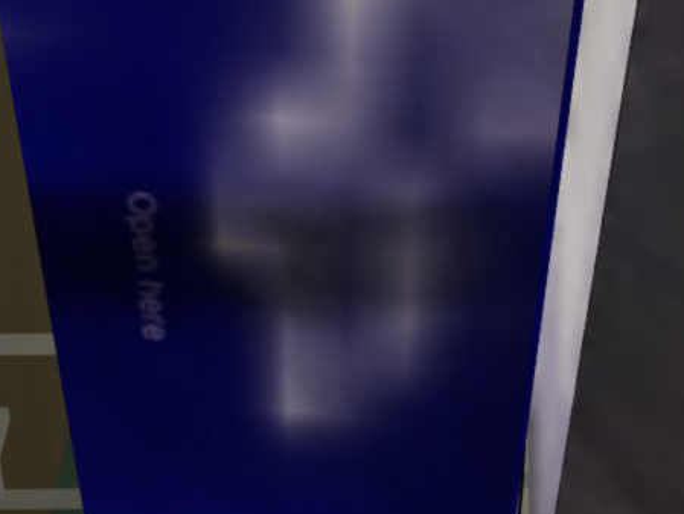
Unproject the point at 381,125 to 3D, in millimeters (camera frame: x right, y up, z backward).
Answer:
(4, 13, -143)

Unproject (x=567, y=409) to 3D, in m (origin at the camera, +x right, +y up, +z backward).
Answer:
(0.026, -0.017, -0.166)

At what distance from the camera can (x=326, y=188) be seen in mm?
149

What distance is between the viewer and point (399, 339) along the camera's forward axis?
0.528 ft

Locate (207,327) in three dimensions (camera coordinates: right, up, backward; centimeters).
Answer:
(-1.5, -0.8, -16.3)

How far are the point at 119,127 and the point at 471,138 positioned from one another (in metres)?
0.035

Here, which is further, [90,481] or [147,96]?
[90,481]

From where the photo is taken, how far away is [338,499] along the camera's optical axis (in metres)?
0.179

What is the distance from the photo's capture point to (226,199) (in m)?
0.151

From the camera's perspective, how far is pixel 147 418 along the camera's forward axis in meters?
0.173

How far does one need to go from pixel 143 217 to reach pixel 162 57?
0.020 metres

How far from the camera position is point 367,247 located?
15.3 cm

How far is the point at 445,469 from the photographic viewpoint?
0.570 feet

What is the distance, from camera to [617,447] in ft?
0.516

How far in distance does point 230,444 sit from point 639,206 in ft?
0.201

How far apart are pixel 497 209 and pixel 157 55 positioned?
0.037m

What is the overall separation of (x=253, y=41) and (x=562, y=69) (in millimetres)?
29

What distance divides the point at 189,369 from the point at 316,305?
0.019 metres

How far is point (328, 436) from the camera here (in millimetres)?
172
